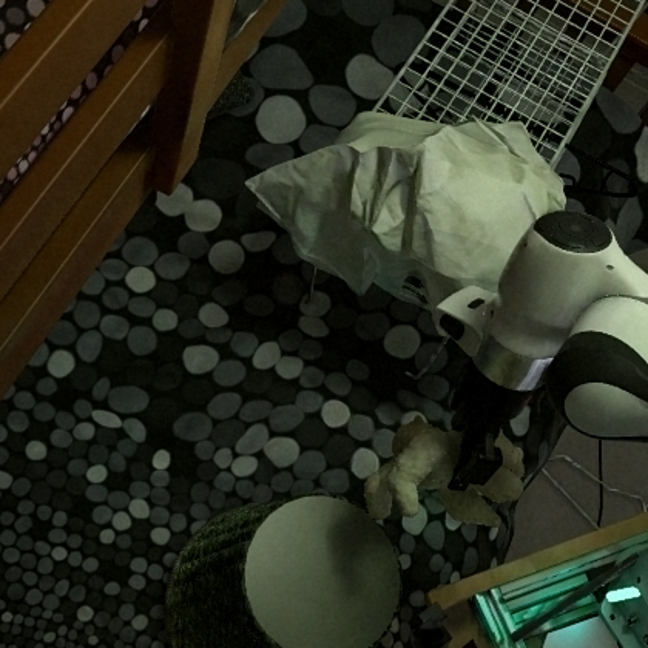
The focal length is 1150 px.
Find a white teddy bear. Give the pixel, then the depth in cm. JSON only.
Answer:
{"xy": [432, 454], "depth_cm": 121.7}

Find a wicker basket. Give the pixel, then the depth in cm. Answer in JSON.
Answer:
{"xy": [309, 614], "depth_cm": 129.2}

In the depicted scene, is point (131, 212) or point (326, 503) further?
point (326, 503)

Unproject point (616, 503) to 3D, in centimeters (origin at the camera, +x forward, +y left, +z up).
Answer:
(261.8, -67.2, -41.4)

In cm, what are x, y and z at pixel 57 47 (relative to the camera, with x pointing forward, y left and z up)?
(64.1, 14.6, 15.2)

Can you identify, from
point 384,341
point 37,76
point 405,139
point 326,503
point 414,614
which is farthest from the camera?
point 384,341

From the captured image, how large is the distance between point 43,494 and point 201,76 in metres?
0.836

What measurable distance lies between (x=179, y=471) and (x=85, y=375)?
19.2 cm

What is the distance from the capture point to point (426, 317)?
1802mm

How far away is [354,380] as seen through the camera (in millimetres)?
1733

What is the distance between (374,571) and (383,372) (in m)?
0.481

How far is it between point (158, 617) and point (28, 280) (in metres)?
0.737

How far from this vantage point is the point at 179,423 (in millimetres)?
1652

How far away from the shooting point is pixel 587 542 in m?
1.690

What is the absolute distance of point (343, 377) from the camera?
1.731 metres

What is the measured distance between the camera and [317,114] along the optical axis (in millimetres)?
1912

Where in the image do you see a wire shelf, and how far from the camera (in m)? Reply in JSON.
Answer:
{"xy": [641, 5], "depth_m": 1.686}

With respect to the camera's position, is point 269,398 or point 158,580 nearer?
point 158,580

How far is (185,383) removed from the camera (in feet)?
5.487

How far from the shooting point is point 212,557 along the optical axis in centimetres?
139.8

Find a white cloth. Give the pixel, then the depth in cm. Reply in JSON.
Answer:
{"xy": [457, 233], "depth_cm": 139.3}
